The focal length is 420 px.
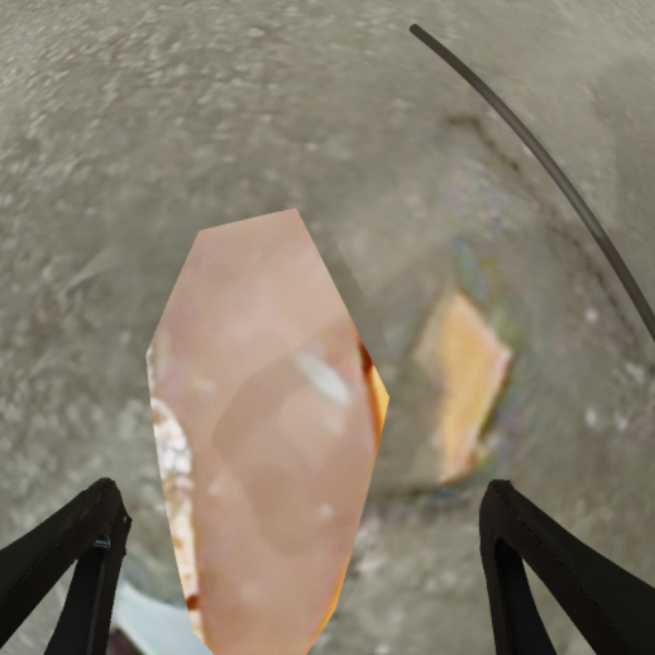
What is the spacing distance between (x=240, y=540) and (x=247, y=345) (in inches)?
2.35

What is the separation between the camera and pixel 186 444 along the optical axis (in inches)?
4.66

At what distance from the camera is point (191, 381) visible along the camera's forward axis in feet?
0.406

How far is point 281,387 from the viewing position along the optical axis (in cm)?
12.4

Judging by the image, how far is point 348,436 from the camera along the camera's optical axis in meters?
0.121

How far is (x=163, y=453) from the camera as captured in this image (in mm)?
117

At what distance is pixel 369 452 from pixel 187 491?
0.183 feet

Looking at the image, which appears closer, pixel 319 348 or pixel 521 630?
pixel 521 630

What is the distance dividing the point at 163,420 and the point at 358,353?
6.3cm

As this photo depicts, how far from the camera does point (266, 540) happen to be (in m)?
0.112

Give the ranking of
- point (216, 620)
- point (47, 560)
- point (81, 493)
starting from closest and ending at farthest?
1. point (47, 560)
2. point (81, 493)
3. point (216, 620)

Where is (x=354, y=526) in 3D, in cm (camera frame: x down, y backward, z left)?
(5.8, -11.4, -0.9)

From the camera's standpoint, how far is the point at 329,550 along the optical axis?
0.112 meters

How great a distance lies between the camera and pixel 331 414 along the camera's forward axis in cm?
12.3

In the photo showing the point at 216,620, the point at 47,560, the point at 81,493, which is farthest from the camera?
the point at 216,620

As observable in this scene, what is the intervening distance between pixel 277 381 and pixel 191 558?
6.1cm

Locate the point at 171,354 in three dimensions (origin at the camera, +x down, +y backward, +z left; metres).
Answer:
(0.009, -0.126, 0.049)

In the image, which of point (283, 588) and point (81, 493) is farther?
point (283, 588)

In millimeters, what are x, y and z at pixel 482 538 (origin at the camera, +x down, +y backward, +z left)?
(53, -92, -40)

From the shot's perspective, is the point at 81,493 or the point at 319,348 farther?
the point at 319,348

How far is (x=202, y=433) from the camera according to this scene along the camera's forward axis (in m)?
0.120

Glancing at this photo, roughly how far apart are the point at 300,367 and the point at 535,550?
83 mm

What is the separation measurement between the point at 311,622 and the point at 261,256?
0.118m
